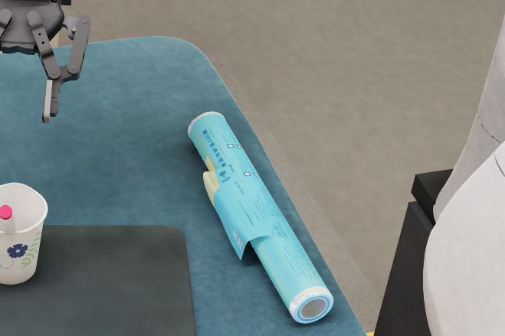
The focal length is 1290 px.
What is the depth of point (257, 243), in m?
1.335
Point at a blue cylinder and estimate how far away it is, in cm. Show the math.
Position in the image: (258, 226)
Edge pixels: (227, 236), (277, 206)
Apparent size = √((277 − 227)² + (236 − 206)²) = 58 px
True size ≈ 6.2 cm
Depth = focal length × true size ÷ apparent size = 1290 × 6.2 ÷ 58 = 137.9 cm
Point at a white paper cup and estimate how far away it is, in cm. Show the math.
Position in the image: (6, 267)
Edge pixels: (5, 184), (24, 280)
Apparent size = √((24 − 5)² + (280 − 184)²) = 98 px
True size ≈ 10.0 cm
Depth = focal length × true size ÷ apparent size = 1290 × 10.0 ÷ 98 = 131.6 cm
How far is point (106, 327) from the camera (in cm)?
127.0
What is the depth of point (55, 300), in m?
1.294
